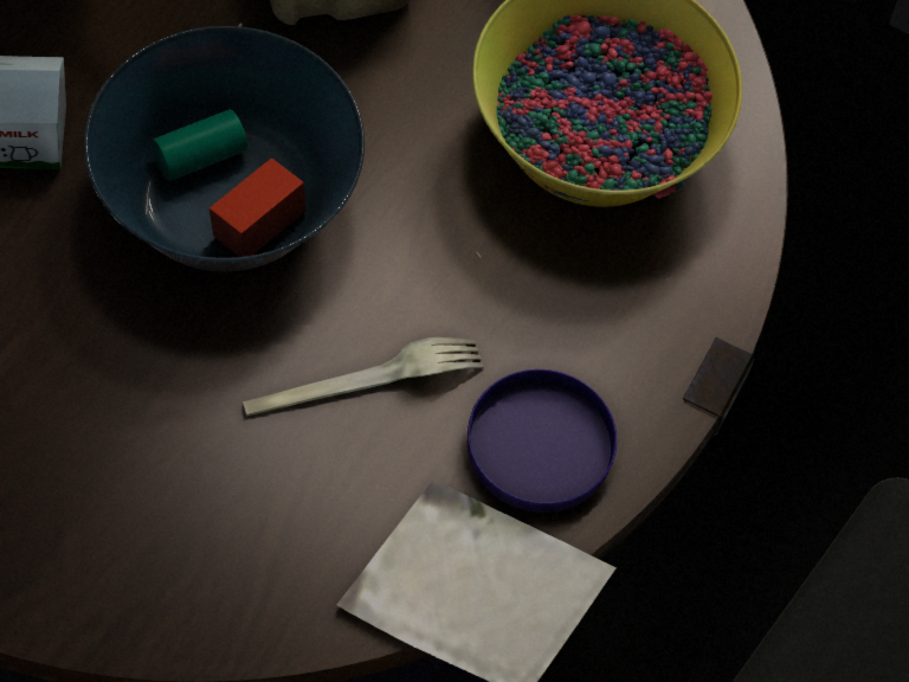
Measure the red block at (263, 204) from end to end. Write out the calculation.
Actual span ≈ 6.5 cm
Endpoints: (219, 241), (297, 177)
Apparent span = √((297 - 219)² + (241 - 177)²) = 101 px
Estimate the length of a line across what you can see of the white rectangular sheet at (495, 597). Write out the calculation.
Actual span ≈ 12.6 cm
Endpoints: (383, 542), (570, 634)
Apparent span = √((570 - 383)² + (634 - 542)²) = 208 px
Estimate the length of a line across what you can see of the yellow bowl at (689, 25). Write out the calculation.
Actual span ≈ 17.1 cm
Endpoints: (477, 103), (740, 103)
Apparent span = 740 - 477 = 263 px
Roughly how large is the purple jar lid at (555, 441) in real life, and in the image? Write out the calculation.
Actual span ≈ 9.3 cm
Endpoints: (467, 441), (616, 441)
Apparent span = 616 - 467 = 149 px
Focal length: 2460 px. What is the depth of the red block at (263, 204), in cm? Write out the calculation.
Depth = focal length × actual span / apparent span = 2460 × 6.5 / 101 = 158.3 cm
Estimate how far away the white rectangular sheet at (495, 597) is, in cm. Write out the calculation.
Depth = focal length × actual span / apparent span = 2460 × 12.6 / 208 = 149.0 cm
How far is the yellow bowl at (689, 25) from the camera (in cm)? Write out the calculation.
Depth = focal length × actual span / apparent span = 2460 × 17.1 / 263 = 159.9 cm
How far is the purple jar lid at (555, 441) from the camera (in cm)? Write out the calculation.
Depth = focal length × actual span / apparent span = 2460 × 9.3 / 149 = 153.5 cm
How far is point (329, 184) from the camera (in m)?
1.586
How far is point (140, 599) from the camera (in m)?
1.468
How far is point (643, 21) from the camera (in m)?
1.646
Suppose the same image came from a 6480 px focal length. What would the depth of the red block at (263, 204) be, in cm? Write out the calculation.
Depth = focal length × actual span / apparent span = 6480 × 6.5 / 101 = 417.0 cm
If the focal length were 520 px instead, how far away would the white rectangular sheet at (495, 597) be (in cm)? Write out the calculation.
Depth = focal length × actual span / apparent span = 520 × 12.6 / 208 = 31.5 cm
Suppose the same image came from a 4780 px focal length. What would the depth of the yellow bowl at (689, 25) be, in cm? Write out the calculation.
Depth = focal length × actual span / apparent span = 4780 × 17.1 / 263 = 310.8 cm
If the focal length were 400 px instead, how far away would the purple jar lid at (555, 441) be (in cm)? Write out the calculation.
Depth = focal length × actual span / apparent span = 400 × 9.3 / 149 = 25.0 cm
